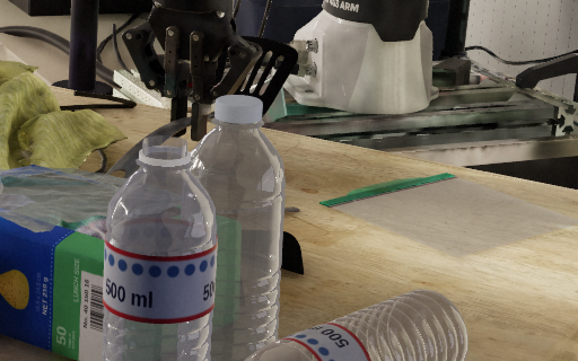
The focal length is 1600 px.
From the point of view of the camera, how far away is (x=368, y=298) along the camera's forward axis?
3.964 feet

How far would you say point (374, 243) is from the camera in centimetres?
132.7

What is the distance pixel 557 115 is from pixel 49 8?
0.83 m

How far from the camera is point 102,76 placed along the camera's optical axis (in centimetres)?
204.5

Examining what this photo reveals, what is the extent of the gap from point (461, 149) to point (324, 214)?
536 millimetres

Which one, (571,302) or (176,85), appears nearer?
(571,302)

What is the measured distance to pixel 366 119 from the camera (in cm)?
183.8

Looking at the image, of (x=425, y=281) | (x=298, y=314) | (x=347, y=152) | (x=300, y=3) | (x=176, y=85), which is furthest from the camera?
(x=300, y=3)

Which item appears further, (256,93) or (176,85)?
(256,93)

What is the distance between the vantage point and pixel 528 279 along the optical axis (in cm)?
126.8

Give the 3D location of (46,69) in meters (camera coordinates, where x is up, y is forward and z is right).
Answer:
(0.146, 2.097, -0.317)

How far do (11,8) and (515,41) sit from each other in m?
0.99

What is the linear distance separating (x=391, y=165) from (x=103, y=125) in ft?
0.91

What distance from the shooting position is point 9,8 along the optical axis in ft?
7.96

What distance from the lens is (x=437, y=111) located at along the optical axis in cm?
190.2

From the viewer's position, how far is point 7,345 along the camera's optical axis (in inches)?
42.74

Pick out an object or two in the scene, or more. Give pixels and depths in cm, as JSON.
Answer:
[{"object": "open bottle", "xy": [180, 251], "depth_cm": 87.4}, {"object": "clear zip bag", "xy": [410, 205], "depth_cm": 142.2}]

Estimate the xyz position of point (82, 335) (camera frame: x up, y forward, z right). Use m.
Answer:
(-0.103, 1.057, -0.136)
